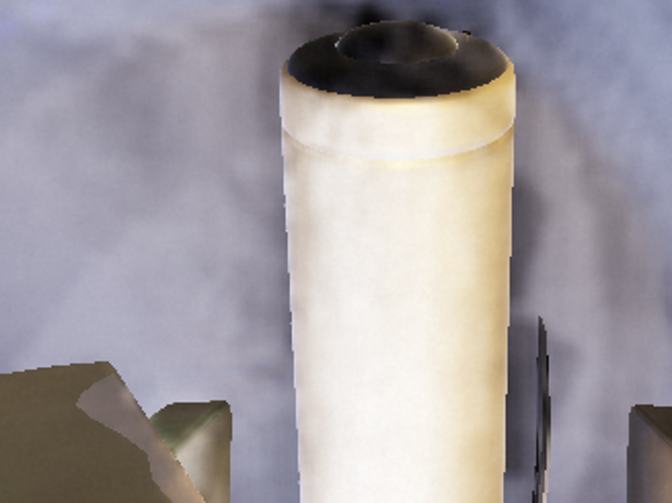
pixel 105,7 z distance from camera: 13.4 centimetres
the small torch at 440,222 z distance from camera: 11.9 centimetres
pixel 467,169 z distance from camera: 11.8 centimetres
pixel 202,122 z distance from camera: 14.0 centimetres
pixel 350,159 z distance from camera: 11.7 centimetres
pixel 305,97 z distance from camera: 11.8 centimetres
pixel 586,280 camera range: 14.7 centimetres
